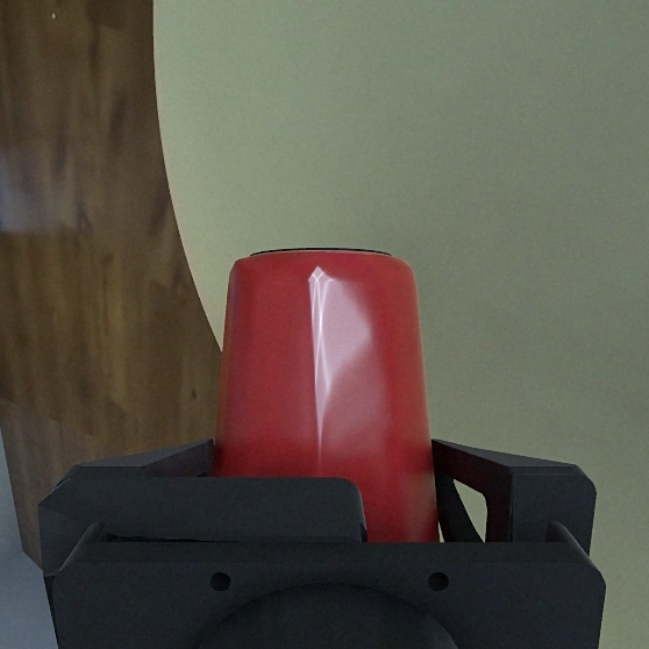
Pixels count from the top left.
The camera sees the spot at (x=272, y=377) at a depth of 16.4 centimeters.
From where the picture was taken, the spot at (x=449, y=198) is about 22.9 centimeters away.
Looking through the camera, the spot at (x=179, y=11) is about 26.4 centimeters away.
